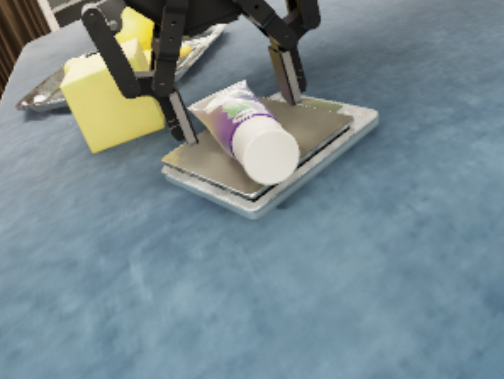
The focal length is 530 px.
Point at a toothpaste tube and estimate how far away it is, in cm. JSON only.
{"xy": [240, 106], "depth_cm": 31.9}
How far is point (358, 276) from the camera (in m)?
0.238
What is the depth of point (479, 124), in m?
0.296
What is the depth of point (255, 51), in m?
0.538
